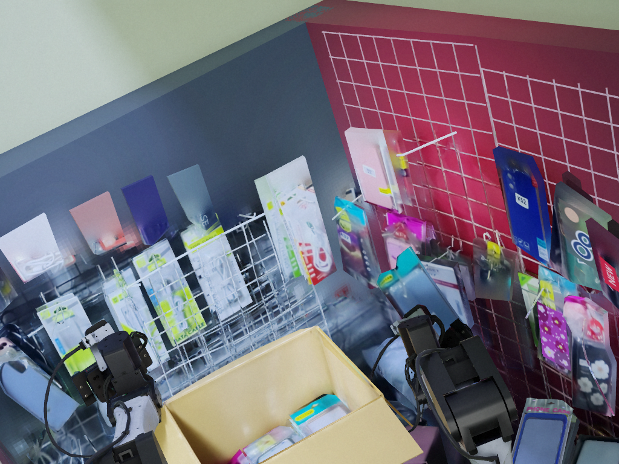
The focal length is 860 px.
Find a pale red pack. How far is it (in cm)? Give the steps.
Position in the image: (101, 218)
Opposite edges: (88, 200), (113, 250)
Apparent span = sqrt((113 - 88)**2 + (250 - 200)**2) = 56 px
True span ~ 10.9 cm
Depth = focal length * true span / apparent span = 860 * 10.9 / 56 = 167.4 cm
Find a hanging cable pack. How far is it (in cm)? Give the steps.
Position in the image: (288, 183)
Opposite edges: (288, 228), (321, 215)
Apparent span = sqrt((321 - 288)**2 + (228 - 215)**2) = 35 px
True span ~ 7.4 cm
Depth = focal length * true span / apparent span = 860 * 7.4 / 35 = 181.8 cm
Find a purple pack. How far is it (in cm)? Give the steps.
Position in the image: (153, 223)
Opposite edges: (136, 181), (159, 238)
Apparent span = sqrt((159 - 136)**2 + (238 - 181)**2) = 61 px
True span ~ 12.2 cm
Depth = focal length * true span / apparent span = 860 * 12.2 / 61 = 172.0 cm
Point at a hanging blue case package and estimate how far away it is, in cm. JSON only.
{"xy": [515, 191], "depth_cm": 138.3}
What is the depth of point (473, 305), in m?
1.841
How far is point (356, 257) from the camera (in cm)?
189.0
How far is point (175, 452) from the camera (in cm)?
141.0
